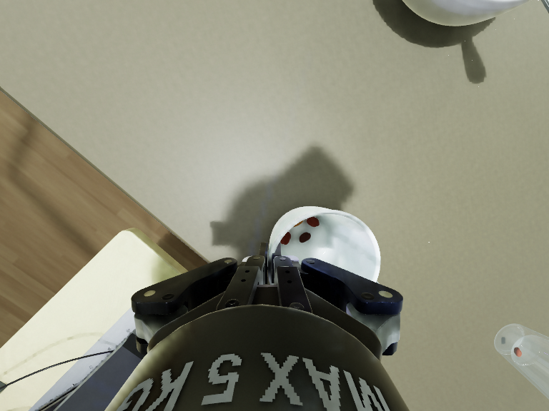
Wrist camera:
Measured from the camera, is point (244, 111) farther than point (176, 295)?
yep

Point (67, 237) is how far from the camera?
1.09 m

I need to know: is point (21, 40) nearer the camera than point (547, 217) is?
yep

